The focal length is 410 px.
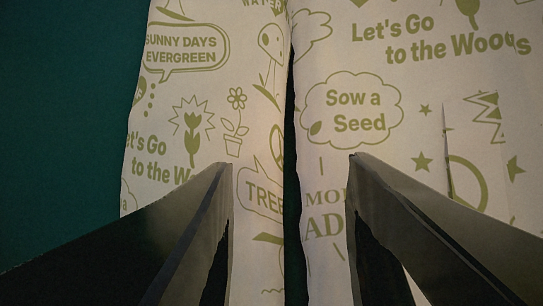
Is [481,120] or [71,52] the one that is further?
[71,52]

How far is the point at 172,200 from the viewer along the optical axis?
5.8 centimetres

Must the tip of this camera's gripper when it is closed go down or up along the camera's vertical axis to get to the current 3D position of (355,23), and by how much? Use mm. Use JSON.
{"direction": "up", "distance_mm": 74}

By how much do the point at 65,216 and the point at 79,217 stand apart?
0.036 feet

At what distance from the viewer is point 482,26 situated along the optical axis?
0.19m

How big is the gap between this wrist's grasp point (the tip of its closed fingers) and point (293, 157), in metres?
0.12

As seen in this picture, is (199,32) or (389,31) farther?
(199,32)

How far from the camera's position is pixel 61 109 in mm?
281

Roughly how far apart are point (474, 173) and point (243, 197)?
0.10m

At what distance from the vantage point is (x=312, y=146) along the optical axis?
191 mm

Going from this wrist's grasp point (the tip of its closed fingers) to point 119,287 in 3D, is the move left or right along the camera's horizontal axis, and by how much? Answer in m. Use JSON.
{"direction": "left", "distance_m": 0.016}

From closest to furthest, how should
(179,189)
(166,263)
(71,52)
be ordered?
(166,263) → (179,189) → (71,52)

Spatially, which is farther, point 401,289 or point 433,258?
point 401,289

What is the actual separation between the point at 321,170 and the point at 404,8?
9.4 cm

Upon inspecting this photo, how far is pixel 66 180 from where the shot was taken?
0.844 feet

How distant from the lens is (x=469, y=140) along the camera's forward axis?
0.567 ft

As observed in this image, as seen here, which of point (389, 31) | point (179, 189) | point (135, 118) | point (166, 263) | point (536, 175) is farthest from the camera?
point (135, 118)

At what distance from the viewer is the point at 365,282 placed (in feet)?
0.25

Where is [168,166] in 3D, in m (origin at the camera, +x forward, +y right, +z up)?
(0.221, -0.056, -0.007)

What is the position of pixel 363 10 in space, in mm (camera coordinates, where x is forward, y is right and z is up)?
(212, 47, 74)

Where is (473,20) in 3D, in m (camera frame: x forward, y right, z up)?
(0.193, 0.095, 0.063)

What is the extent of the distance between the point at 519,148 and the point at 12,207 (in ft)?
0.95

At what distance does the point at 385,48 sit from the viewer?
7.91 inches

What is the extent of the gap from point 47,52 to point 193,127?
0.16 metres

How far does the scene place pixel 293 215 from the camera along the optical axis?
20.1 centimetres

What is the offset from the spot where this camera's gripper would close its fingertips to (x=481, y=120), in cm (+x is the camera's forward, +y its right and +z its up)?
(8.2, 8.6, 2.1)

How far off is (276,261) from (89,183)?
0.13 meters
